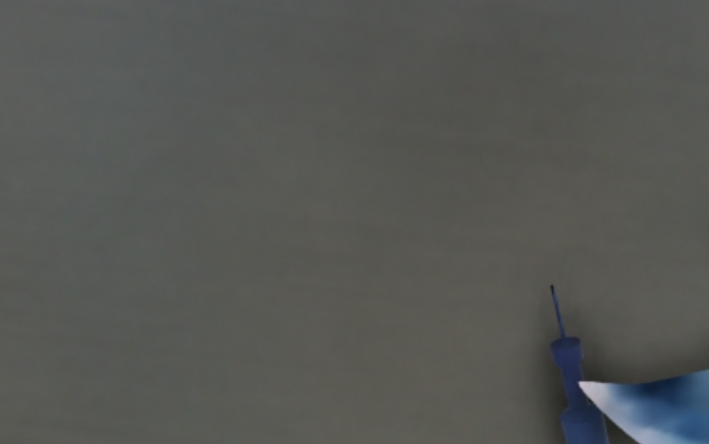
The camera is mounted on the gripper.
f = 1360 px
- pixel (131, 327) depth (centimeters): 26.2
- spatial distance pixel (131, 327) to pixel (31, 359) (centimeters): 2.1
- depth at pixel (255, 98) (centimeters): 24.5
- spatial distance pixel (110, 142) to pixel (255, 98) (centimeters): 2.8
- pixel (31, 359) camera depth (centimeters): 26.5
